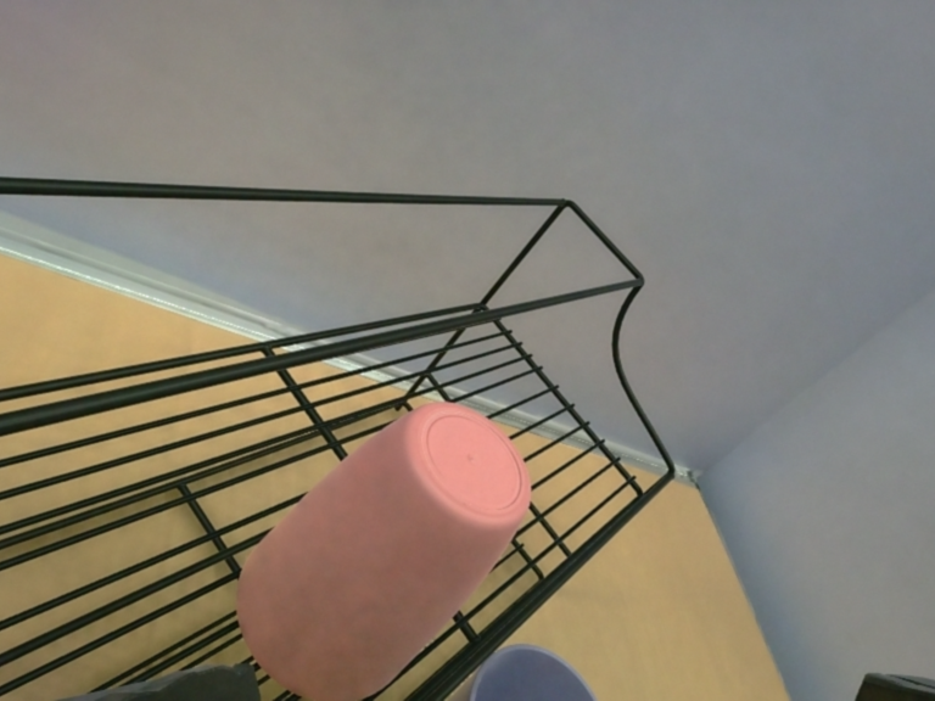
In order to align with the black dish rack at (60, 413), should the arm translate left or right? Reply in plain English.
Left, judging by the image.
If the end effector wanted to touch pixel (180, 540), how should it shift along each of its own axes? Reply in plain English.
In the end effector's own frame, reaching pixel (180, 540) takes a move of 22.0 cm to the left, 20.5 cm down and 27.1 cm forward.
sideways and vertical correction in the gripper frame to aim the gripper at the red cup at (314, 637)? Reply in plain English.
It's 8.2 cm to the left and 11.8 cm down.
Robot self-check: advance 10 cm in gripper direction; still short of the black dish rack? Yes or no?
no
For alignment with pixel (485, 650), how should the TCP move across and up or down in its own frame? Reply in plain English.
Aligning the claw with pixel (485, 650) in the gripper's frame takes 2.6 cm to the left and 16.2 cm down.
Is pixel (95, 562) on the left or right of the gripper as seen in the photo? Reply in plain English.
That's left.
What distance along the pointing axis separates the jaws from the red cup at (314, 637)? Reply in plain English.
Roughly 11.5 cm.
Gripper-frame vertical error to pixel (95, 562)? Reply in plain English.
The gripper's vertical error to pixel (95, 562), expressed in its own frame, is 19.1 cm down.
